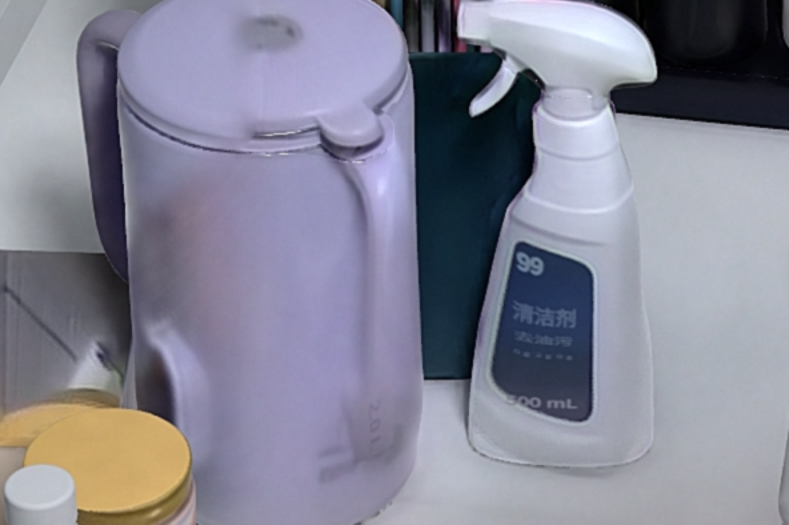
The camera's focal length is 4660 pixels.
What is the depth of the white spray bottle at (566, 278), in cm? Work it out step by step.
True span ≈ 7.9 cm
Opposite edges: (489, 278), (642, 278)
Apparent span = 642 - 489 = 153 px
Distance from the camera = focal length × true span / apparent span = 4660 × 7.9 / 153 = 240.6 cm
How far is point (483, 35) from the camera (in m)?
2.226
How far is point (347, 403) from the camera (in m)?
2.258
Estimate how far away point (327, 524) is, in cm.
230.0
